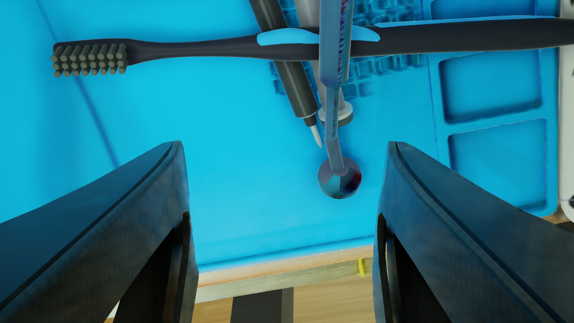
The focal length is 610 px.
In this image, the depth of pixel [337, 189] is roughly 25.3 centimetres.
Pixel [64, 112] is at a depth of 25.6 centimetres.
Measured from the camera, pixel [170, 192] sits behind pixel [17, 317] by 4.2 centimetres.
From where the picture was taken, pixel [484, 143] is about 26.4 centimetres away.
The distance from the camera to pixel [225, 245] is 29.3 centimetres.
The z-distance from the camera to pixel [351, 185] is 25.4 centimetres.
